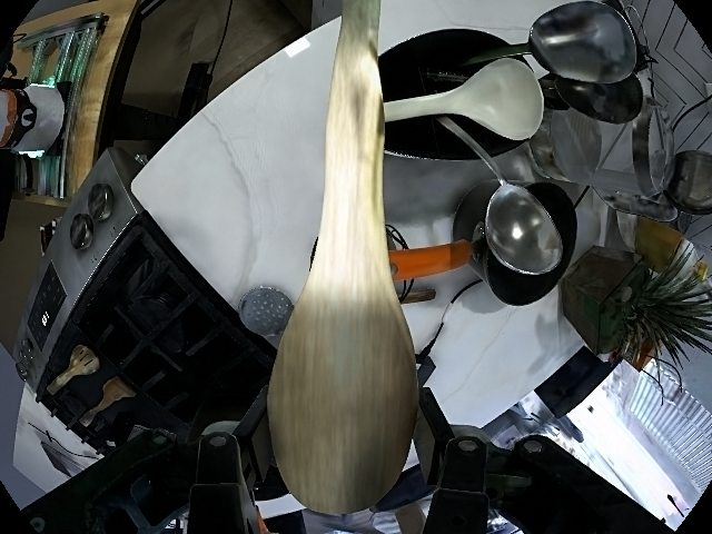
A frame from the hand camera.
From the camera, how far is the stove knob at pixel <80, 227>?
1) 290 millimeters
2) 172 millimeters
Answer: 1
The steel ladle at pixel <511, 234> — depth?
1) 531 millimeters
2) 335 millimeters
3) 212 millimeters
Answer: 3
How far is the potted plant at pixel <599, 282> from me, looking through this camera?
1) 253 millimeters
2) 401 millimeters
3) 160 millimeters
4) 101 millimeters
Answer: 2
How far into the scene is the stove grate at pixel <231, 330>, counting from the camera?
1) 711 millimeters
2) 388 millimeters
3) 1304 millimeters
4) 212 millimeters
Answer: 2
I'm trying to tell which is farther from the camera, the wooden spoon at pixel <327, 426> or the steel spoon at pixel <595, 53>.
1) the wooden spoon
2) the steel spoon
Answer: 2
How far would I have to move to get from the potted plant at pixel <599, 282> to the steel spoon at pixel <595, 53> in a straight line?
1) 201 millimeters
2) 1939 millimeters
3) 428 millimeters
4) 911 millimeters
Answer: 3
